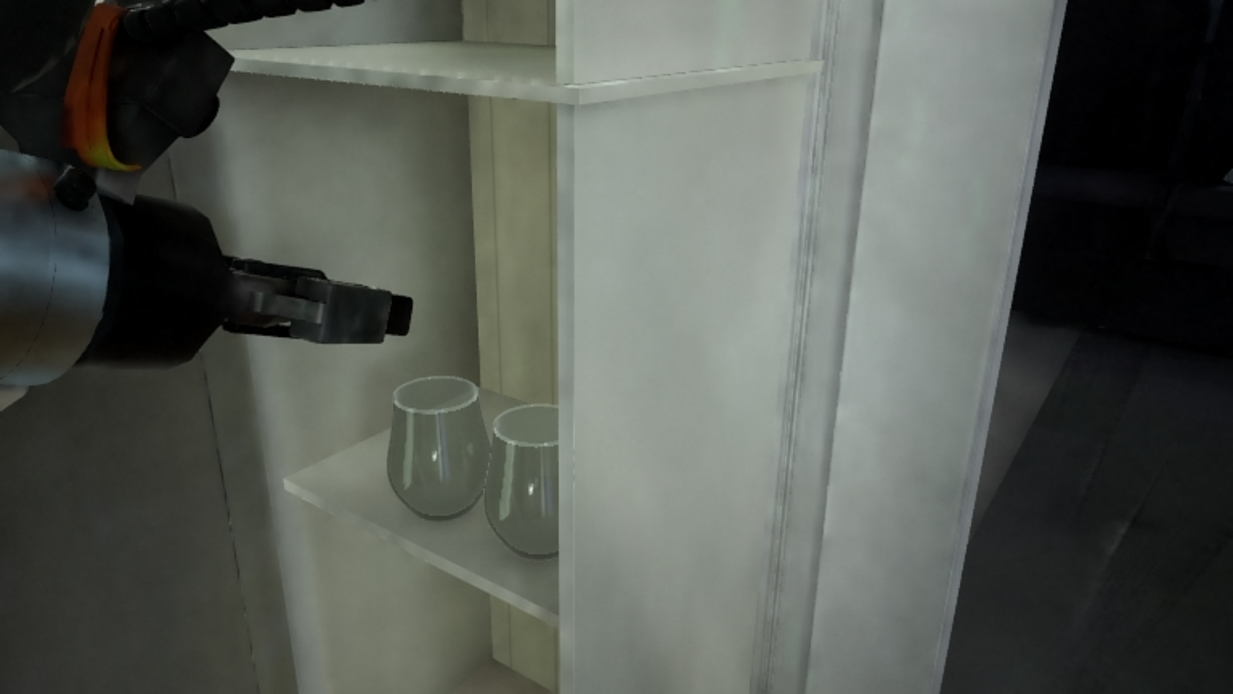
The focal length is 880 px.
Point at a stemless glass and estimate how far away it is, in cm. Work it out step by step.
Position in the image: (424, 436)
Opposite edges: (439, 375), (439, 522)
Size in the image = 522 − 375 = 147 px
Actual size ≈ 12.2 cm
Depth = focal length × actual size / size in the image = 880 × 12.2 / 147 = 73.0 cm
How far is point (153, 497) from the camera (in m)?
0.629
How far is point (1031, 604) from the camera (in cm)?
139.1
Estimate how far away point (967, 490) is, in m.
0.723
